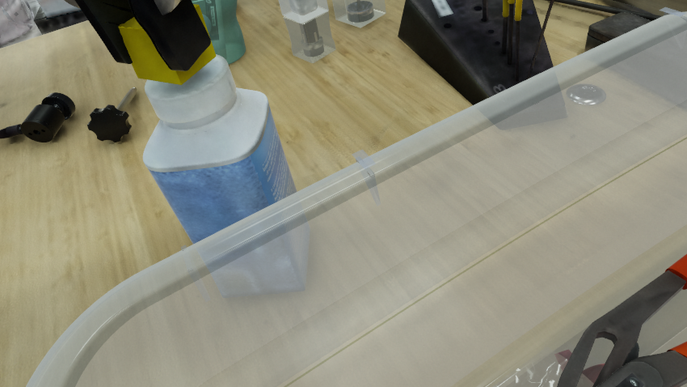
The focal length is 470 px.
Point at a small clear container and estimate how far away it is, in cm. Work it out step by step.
Position in the image: (302, 19)
Endpoints: (285, 23), (328, 11)
Apparent size = sqrt((328 - 285)**2 + (23 - 11)**2) = 45 px
Actual size ~ 4.7 cm
Depth = focal length * actual size / apparent size = 470 * 4.7 / 45 = 49.1 cm
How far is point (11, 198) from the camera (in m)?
0.402
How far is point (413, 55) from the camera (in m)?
0.498
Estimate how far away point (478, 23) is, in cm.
45.9
